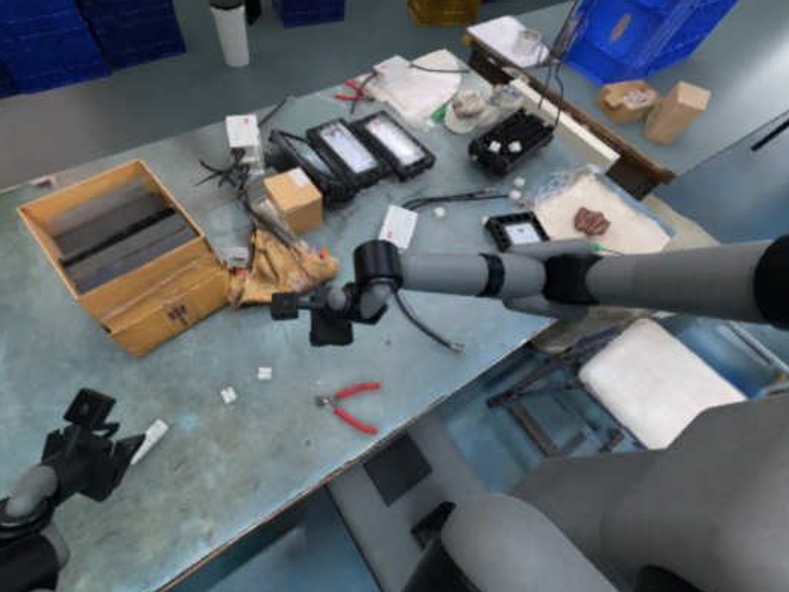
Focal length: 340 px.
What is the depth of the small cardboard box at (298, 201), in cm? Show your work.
Physical size ≈ 15.4 cm
Opposite edges: (278, 174), (317, 227)
Size in pixels = sqrt((317 - 278)^2 + (227 - 174)^2) = 66 px
Depth = focal length * physical size / size in pixels = 340 * 15.4 / 66 = 79.3 cm
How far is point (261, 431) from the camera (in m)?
0.644
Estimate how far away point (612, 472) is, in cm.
38.5
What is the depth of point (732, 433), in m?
0.260
